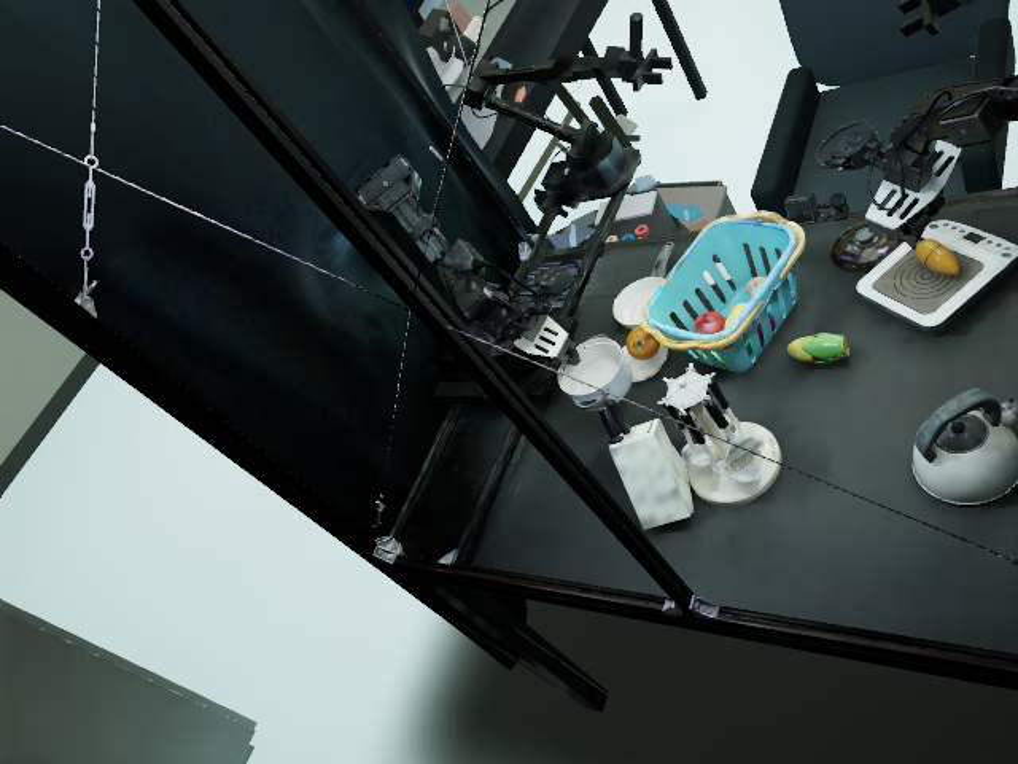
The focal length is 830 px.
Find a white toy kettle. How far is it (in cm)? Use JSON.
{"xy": [985, 487], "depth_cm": 98.6}
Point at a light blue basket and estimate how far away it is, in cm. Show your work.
Location: (719, 242)
Opposite edges: (685, 253), (782, 322)
Size in pixels = sqrt((782 - 685)^2 + (322 - 253)^2) = 119 px
True size: about 19.2 cm
Distance = focal length * true size / size in pixels = 830 * 19.2 / 119 = 133.9 cm
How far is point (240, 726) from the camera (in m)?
2.37
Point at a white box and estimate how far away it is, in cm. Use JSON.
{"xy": [657, 468], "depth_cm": 118.1}
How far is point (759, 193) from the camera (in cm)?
178.8
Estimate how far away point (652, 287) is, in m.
1.55
